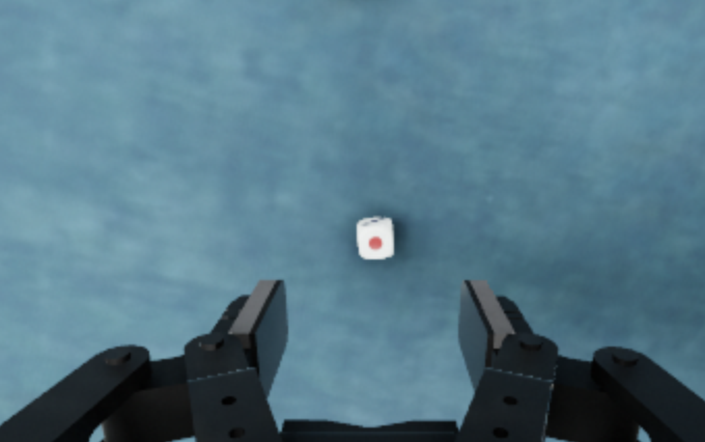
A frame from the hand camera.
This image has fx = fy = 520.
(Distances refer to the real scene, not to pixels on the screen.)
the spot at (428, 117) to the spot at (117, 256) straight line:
17.3 cm
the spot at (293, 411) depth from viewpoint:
29.5 cm
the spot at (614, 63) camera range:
23.5 cm
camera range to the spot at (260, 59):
24.5 cm
